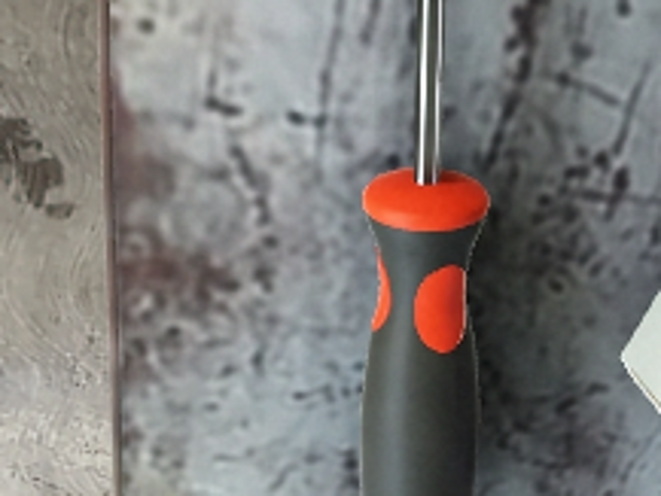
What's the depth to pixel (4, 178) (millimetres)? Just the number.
1099
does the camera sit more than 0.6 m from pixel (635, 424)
no
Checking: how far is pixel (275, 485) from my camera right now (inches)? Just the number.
12.0
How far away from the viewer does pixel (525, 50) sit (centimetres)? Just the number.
26.0
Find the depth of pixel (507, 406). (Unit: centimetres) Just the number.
30.1
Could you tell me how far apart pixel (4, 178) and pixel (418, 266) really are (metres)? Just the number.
0.909
